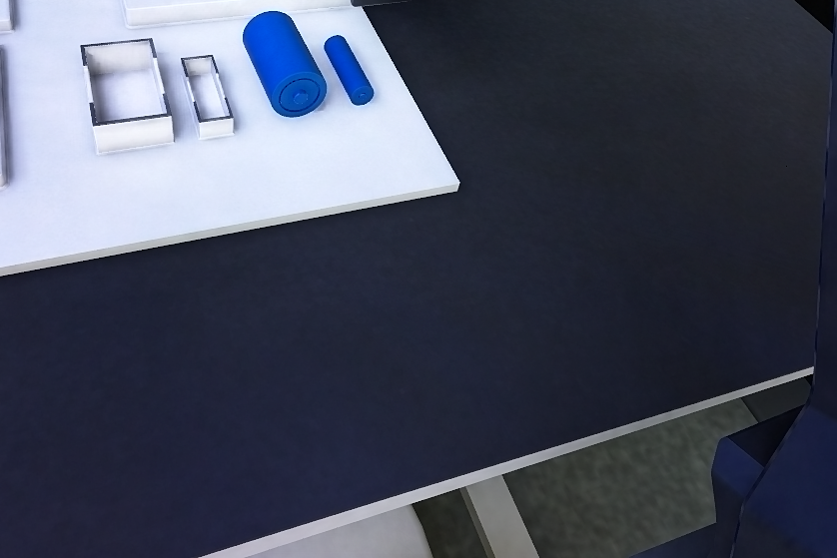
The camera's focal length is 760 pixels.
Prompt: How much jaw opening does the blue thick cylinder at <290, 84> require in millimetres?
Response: 33mm

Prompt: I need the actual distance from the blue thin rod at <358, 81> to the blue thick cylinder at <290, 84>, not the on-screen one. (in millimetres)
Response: 45mm

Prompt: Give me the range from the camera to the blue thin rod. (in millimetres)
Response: 436mm

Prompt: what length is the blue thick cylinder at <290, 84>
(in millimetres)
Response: 65mm

